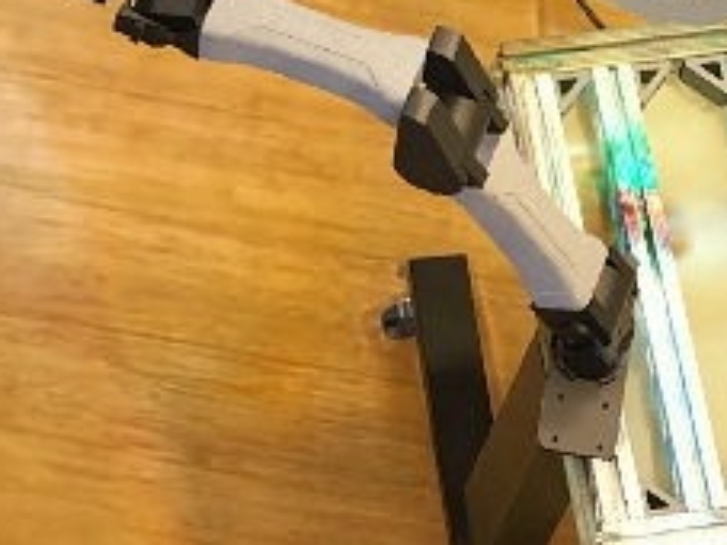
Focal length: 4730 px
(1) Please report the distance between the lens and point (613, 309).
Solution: Close to 410 centimetres.
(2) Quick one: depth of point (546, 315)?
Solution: Depth: 411 centimetres.
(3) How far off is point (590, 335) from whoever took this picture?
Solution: The camera is 410 centimetres from point (590, 335).
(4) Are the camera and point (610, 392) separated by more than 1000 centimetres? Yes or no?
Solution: No.
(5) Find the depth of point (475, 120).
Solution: Roughly 392 centimetres.
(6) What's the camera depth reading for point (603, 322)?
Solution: It's 409 centimetres away.
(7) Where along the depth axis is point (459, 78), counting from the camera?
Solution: It's roughly 390 centimetres from the lens.
